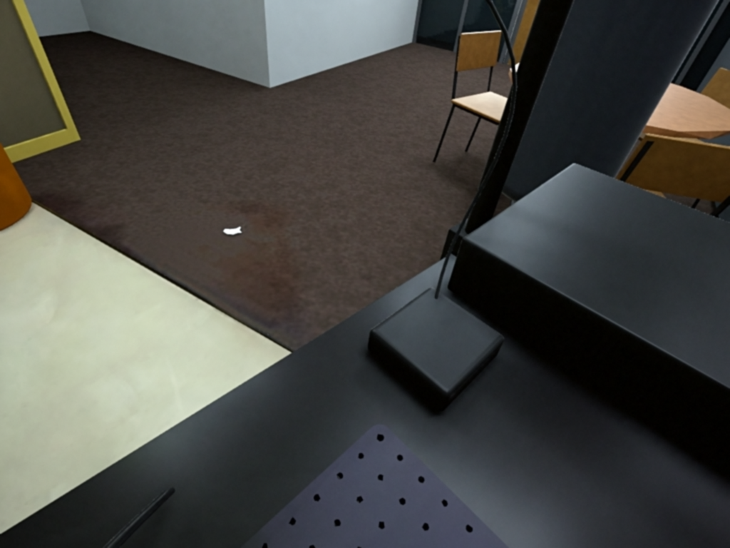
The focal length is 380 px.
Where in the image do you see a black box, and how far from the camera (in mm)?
(604, 303), 410 mm

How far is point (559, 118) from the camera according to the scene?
1.015 m

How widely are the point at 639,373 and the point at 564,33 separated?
2.933 ft

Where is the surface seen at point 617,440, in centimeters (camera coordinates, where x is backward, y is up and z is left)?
(-39.5, -17.1, -26.0)

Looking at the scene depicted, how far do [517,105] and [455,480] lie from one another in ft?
1.353

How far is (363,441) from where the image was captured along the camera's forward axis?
1.181 feet

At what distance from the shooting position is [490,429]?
39.3 cm

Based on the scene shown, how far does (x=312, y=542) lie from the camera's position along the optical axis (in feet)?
0.977

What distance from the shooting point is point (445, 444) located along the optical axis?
37.7 centimetres

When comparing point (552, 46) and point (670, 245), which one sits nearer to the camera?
point (552, 46)

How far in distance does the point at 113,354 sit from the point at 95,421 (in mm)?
258

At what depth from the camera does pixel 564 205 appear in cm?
56.2

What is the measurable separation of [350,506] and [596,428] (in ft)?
0.888

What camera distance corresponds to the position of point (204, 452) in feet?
1.162

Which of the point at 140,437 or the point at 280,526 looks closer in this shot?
the point at 280,526

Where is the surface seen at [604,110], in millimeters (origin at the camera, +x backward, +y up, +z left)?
(-964, 411, -602)

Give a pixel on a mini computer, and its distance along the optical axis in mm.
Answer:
(408, 343), 420 mm

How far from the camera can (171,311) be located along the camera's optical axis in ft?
5.110

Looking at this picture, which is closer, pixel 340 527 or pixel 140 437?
pixel 340 527
